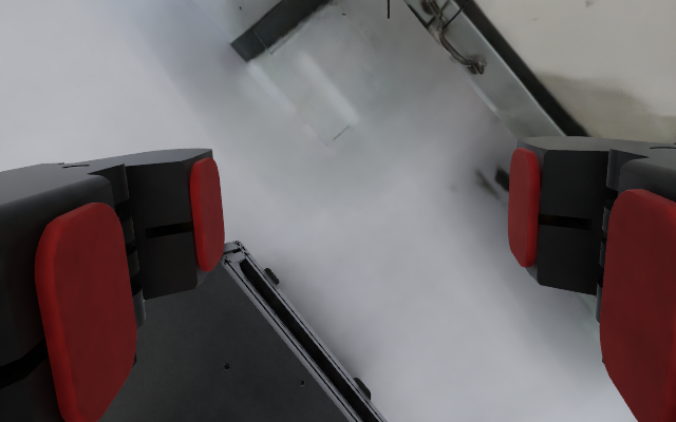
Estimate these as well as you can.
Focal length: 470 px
Question: What's the distance from my viewpoint to point <593, 233> in millimeters? Digits only.
Answer: 120

Question: How far away from the viewer does point <39, 168> sit in millimeters? Digits only.
Answer: 111

Question: Depth to point <127, 420>, please. Answer in millimeters. Digits only.
Answer: 741

Question: Has point <230, 330> got more than 500 mm of space between it and the camera?
Answer: Yep.

